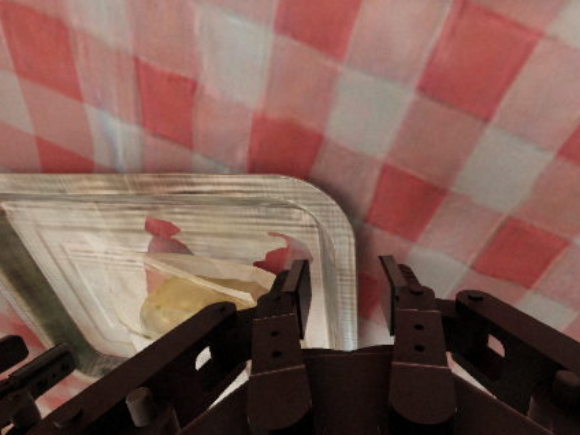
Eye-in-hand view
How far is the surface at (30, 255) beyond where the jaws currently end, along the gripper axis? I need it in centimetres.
around 7.1 cm
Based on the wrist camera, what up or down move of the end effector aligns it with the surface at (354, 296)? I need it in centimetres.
down by 1.3 cm
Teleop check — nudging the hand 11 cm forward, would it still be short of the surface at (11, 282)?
nope
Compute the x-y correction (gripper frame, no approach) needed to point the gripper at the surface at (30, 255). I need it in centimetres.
left by 21.8 cm and down by 1.4 cm
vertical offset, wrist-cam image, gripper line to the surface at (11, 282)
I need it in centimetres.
down by 3.2 cm
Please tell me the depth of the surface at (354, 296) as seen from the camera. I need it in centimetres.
around 16.8 cm
